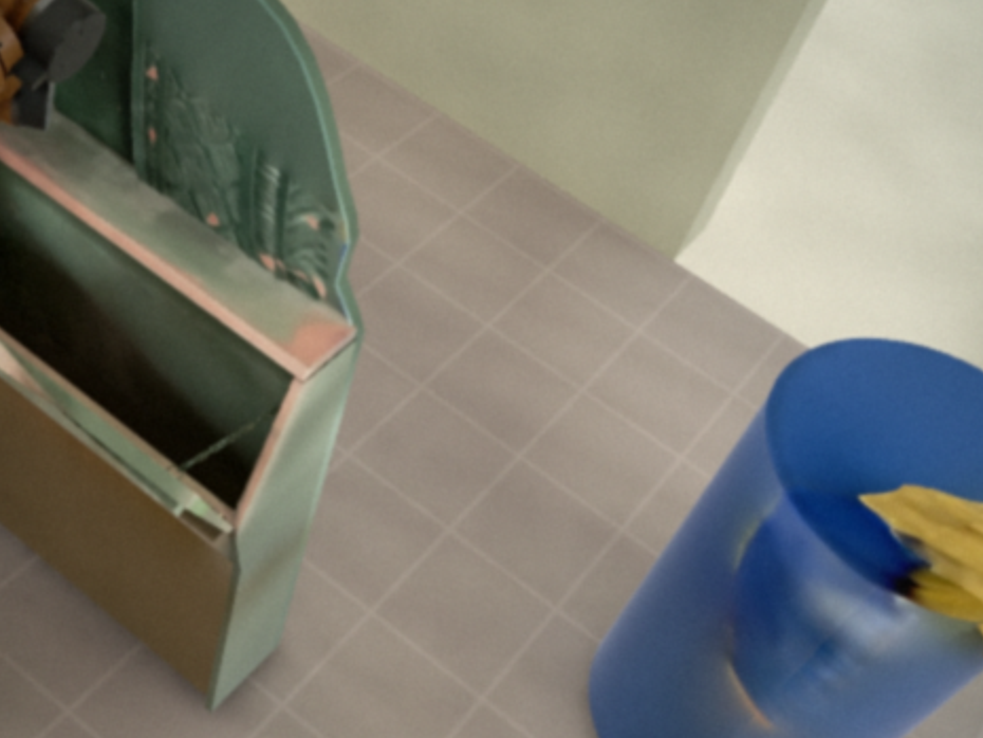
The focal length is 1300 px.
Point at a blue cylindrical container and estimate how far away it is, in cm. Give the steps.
Pixel: (774, 588)
Edge pixels: (708, 486), (947, 700)
Apparent size = sqrt((947 - 708)**2 + (700 - 486)**2) = 321 px
Actual size ~ 52.2 cm
Distance = focal length * actual size / apparent size = 1300 * 52.2 / 321 = 211.4 cm
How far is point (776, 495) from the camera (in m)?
2.044
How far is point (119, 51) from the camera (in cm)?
191.9
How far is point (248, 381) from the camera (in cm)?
220.9
